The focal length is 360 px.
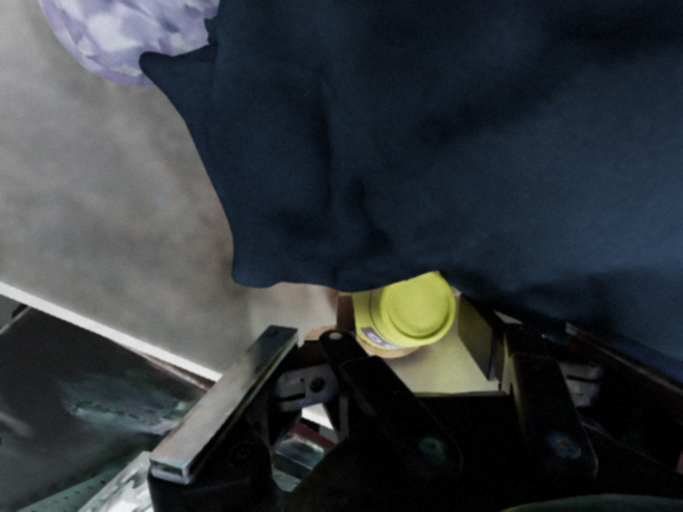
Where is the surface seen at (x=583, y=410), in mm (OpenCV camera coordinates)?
(79, 51, 120)

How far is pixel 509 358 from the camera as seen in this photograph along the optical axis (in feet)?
0.360

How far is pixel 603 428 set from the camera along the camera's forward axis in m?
0.112

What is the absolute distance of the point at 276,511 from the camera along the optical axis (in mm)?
73

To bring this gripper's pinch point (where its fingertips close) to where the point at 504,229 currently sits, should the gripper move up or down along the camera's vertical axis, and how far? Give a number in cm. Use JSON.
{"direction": "up", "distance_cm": 3.3}

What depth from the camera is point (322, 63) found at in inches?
3.39

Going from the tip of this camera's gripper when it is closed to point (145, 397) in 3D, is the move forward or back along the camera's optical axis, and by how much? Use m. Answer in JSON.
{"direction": "forward", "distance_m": 0.122}

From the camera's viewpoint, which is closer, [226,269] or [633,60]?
[633,60]

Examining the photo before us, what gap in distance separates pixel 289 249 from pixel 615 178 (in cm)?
9.0

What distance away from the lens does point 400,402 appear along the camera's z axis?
84 millimetres

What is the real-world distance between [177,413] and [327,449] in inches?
6.06

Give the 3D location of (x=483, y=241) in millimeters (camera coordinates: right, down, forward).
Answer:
(38, -4, 97)

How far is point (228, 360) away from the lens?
0.140 metres

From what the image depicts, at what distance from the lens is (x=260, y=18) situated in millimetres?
84

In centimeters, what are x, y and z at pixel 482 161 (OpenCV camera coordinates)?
(3.1, -2.0, 7.9)

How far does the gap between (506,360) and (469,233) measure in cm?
4.9

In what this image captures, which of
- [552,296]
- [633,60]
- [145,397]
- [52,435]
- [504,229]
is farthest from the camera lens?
[52,435]

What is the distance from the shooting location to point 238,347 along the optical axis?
5.74 inches

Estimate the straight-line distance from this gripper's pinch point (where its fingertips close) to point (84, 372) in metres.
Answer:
0.251

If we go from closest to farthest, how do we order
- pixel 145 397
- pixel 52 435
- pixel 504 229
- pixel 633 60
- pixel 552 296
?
pixel 633 60 < pixel 504 229 < pixel 552 296 < pixel 145 397 < pixel 52 435

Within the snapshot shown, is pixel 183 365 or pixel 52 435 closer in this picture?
pixel 183 365

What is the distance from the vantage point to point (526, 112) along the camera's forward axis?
2.84 inches

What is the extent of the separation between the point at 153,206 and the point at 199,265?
3.2 centimetres

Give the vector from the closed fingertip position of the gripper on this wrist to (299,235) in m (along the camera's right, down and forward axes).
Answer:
(-0.044, -0.033, -0.057)

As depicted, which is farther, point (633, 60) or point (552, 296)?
point (552, 296)

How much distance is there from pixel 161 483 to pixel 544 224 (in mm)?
100

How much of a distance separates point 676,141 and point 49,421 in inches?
17.40
